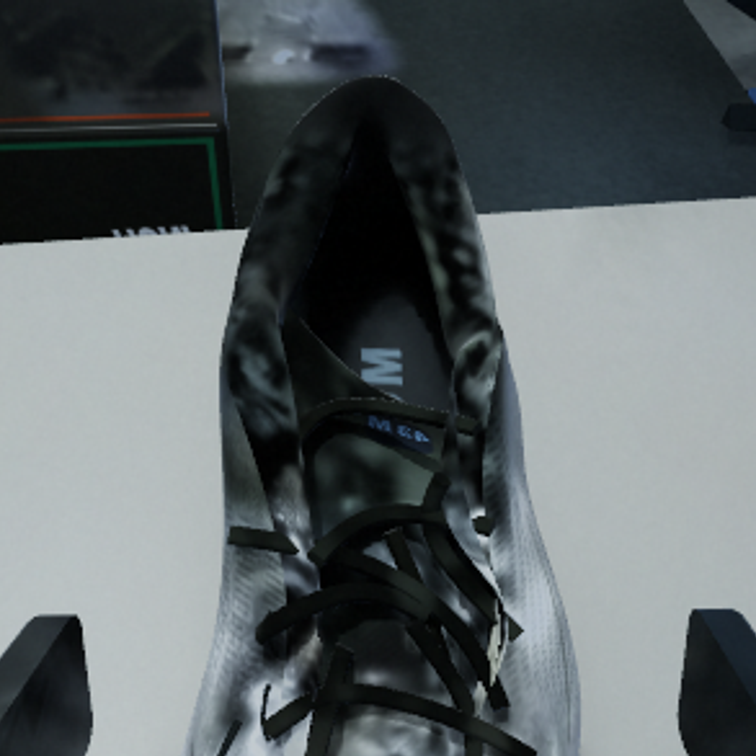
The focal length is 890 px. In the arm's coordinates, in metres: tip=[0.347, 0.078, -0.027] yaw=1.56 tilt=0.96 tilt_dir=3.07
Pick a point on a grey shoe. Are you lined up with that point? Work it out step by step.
Grey shoe: pixel (313, 589)
Spot straight below the gripper: (366, 732)
Error right in the image ≈ -0.013 m
Error up in the image ≈ 0.022 m
Image right, in the arm's axes = (cos(yaw), sin(yaw)) = (cos(1.56), sin(1.56)) = (0.011, 1.000)
Image up, in the arm's axes = (-sin(yaw), cos(yaw)) = (-1.000, 0.011)
Move = error right · image right + error up · image up = -0.013 · (0.011, 1.000) + 0.022 · (-1.000, 0.011) = (-0.022, -0.013) m
Goal = tip + move = (0.347, 0.078) + (-0.022, -0.013) = (0.325, 0.065) m
Length of the move = √((-0.022)² + (-0.013)²) = 0.026 m
Lined up (within 0.02 m)? 0.026 ≥ 0.02, so no
